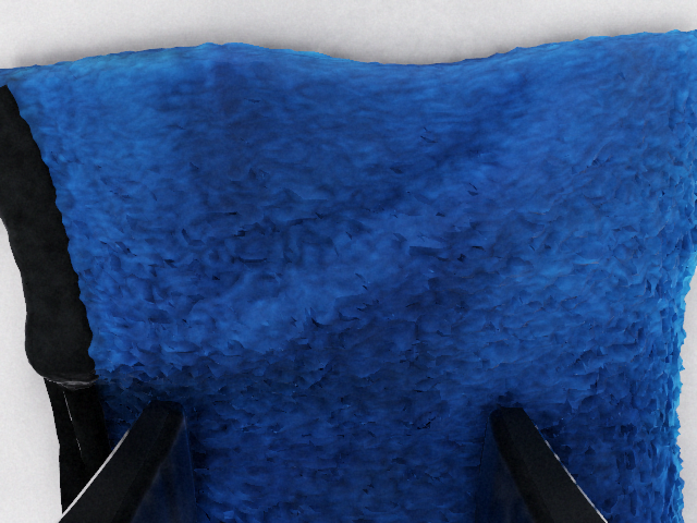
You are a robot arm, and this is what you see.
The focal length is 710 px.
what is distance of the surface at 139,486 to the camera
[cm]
8.5cm

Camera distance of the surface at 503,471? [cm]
9.3cm

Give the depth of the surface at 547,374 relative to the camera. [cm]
10.6cm

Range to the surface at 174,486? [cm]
9.7cm

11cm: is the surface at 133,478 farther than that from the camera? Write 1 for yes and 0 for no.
0

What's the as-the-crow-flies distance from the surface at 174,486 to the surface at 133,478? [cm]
1.1cm

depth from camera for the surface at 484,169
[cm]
9.3cm

